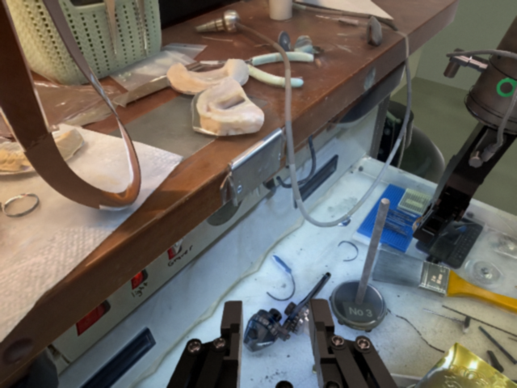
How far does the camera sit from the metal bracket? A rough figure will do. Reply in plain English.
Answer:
Its depth is about 31 cm.
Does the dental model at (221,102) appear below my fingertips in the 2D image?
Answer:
No.
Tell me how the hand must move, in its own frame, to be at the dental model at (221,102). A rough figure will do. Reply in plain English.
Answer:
4 cm to the left, 7 cm up and 19 cm forward.
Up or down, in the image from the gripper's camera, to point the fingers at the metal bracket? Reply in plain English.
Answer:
It has to go up to point at the metal bracket.
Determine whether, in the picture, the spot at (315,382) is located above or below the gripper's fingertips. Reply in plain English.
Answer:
In the picture, the spot at (315,382) is below the gripper's fingertips.
